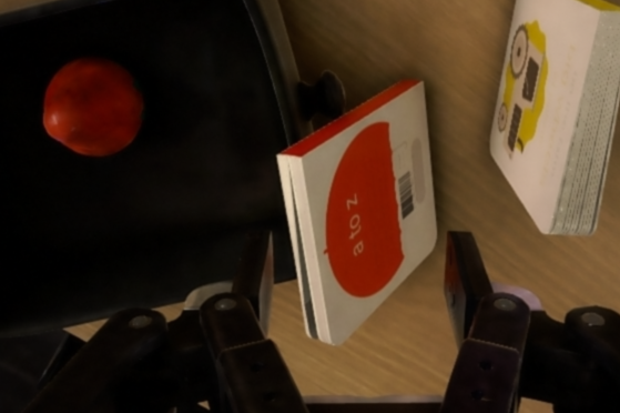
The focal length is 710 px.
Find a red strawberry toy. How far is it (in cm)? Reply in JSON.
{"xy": [108, 98], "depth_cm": 30.8}
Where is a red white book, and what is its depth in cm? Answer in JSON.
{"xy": [332, 214], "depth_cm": 28.9}
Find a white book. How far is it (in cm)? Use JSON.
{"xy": [536, 149], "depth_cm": 29.2}
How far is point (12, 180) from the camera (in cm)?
35.5
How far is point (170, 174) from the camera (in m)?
0.357
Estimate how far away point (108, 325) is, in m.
0.157
